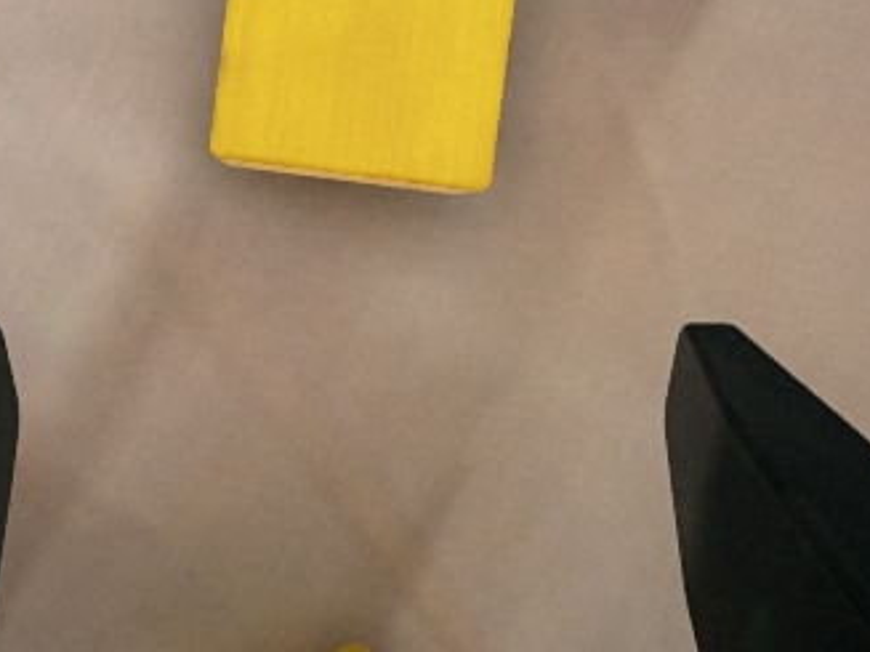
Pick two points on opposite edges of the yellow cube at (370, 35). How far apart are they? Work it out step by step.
Real span ≈ 3.0 cm
Edges: (226, 17), (508, 53)
Span in pixels = √((508 − 226)² + (53 − 17)²) = 284 px
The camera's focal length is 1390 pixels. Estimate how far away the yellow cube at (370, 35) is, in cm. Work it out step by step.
Distance from the camera = focal length × real span / span in pixels = 1390 × 3.0 / 284 = 14.7 cm
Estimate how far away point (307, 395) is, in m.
0.176
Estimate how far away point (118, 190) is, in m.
0.174
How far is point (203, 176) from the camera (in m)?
0.174
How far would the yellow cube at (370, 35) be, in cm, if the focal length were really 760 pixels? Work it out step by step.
Distance from the camera = focal length × real span / span in pixels = 760 × 3.0 / 284 = 8.0 cm
